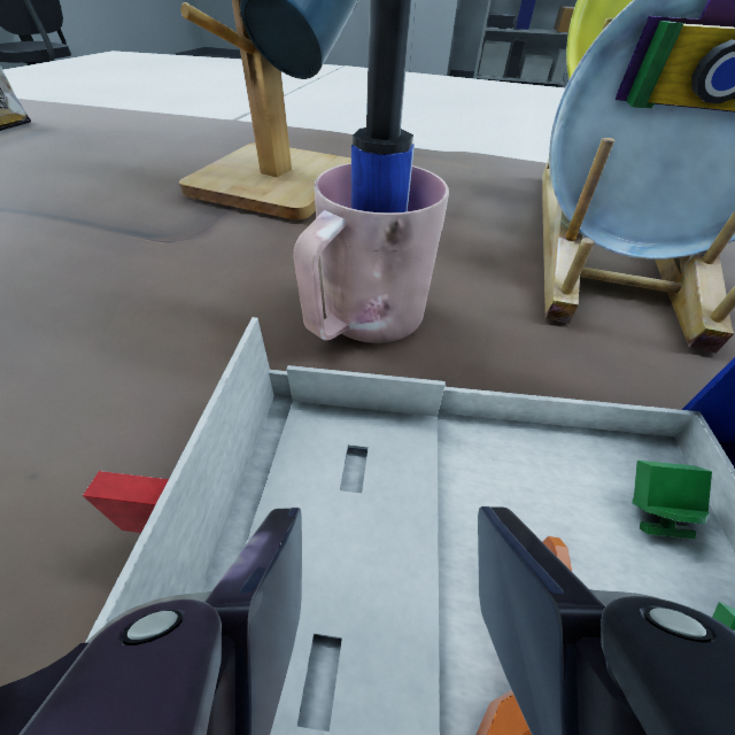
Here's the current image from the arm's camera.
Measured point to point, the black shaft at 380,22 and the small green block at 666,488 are 24.8 centimeters apart.
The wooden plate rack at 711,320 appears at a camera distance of 27.2 centimeters.
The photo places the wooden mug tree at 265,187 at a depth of 42.5 centimeters.
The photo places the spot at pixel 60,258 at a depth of 33.6 centimeters.
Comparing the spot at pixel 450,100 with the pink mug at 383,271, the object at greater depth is the spot at pixel 450,100.
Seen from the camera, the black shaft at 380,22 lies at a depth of 17.4 centimeters.
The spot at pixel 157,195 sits 43.0 centimeters from the camera.
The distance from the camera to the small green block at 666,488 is 17.4 centimeters.
